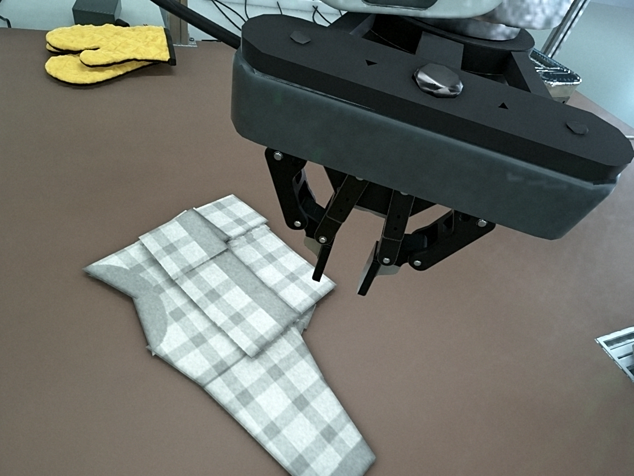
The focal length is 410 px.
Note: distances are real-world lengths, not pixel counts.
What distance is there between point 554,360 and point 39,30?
1.114m

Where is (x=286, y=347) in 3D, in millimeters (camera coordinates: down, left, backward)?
(120, 34, -454)

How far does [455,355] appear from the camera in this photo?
504 mm

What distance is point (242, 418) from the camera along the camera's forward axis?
1.293 ft

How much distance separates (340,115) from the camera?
0.121m

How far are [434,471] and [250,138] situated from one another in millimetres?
396

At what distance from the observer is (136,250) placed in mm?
503

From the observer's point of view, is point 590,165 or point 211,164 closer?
point 590,165

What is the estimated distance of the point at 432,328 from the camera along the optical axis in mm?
525

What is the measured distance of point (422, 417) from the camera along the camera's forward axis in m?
0.439

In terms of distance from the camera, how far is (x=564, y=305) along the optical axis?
608 mm

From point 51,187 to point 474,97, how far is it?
59.8 centimetres

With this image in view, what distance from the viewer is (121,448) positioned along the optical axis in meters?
0.360

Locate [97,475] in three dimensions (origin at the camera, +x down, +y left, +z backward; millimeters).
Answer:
(197, 182, -343)

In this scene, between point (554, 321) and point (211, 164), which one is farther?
point (211, 164)

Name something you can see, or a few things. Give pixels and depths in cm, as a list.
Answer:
- checkered cloth (201, 296): 46.4 cm
- yellow oven mitt (96, 47): 79.1 cm

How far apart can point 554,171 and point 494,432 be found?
0.417 m

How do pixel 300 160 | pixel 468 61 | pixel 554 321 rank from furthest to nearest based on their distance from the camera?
pixel 554 321
pixel 300 160
pixel 468 61
